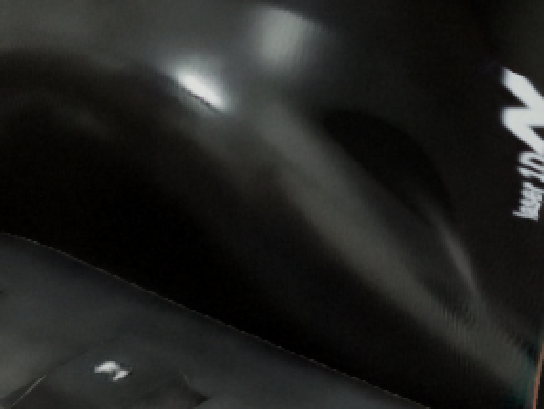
The camera sees the spot at (113, 8) at a depth of 492 mm.
Straight-line distance, the spot at (497, 333) to the spot at (113, 8): 75 mm.
The spot at (310, 127) has a depth from the camera of 471 mm.
